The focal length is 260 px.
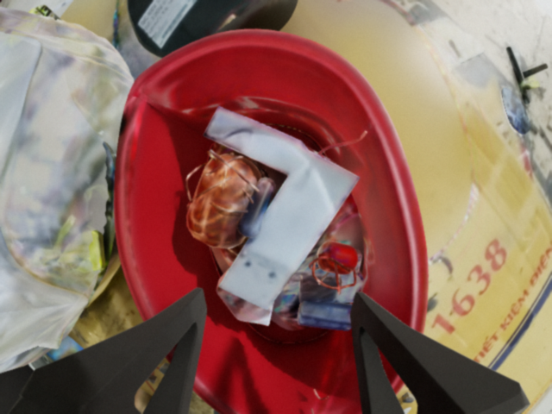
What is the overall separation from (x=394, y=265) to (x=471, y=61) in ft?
0.694

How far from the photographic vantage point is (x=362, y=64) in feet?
0.553

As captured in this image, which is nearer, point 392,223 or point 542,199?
point 392,223

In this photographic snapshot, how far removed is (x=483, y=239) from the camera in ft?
0.584

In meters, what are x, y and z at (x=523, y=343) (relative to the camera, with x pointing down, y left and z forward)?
(0.165, -0.300, 0.185)

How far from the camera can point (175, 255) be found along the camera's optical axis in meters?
0.133

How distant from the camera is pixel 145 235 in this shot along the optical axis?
109mm

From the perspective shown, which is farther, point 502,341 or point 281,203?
point 502,341

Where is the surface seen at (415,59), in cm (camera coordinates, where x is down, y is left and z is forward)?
(-11.8, -11.1, 16.7)

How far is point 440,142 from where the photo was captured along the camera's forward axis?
171 mm

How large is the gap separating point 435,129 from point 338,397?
19.6 cm

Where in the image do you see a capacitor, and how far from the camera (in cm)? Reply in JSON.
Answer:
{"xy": [321, 311], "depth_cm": 15.0}

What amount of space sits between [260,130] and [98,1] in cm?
26.0

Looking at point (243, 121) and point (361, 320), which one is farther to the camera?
point (243, 121)

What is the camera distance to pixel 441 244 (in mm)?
181

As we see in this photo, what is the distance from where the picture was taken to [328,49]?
0.293 feet

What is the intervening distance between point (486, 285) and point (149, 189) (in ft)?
0.900

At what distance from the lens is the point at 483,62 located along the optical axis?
0.559 feet
